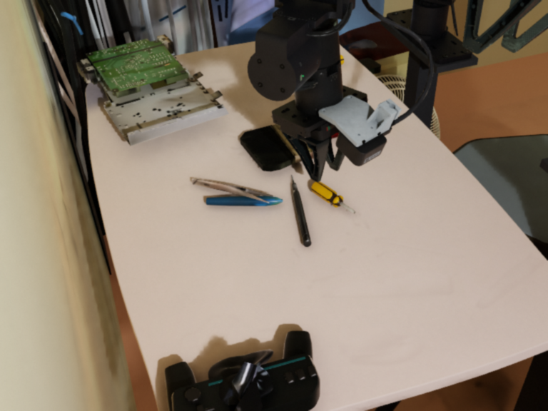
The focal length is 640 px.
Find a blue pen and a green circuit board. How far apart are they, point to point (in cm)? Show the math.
Blue pen: at (237, 203), depth ≈ 83.4 cm
Green circuit board: at (153, 62), depth ≈ 104.2 cm
Offset in the image plane ≈ 27.3 cm
Depth offset = 104.2 - 83.4 = 20.8 cm
Straight-line distance = √(offset in the image plane² + depth offset²) = √(27.3² + 20.8²) = 34.3 cm
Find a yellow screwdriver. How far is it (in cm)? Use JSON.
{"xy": [327, 197], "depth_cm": 83.0}
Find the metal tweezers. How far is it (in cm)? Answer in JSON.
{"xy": [243, 192], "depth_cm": 83.5}
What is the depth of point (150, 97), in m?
1.00
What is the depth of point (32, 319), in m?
0.39
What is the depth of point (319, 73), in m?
0.71
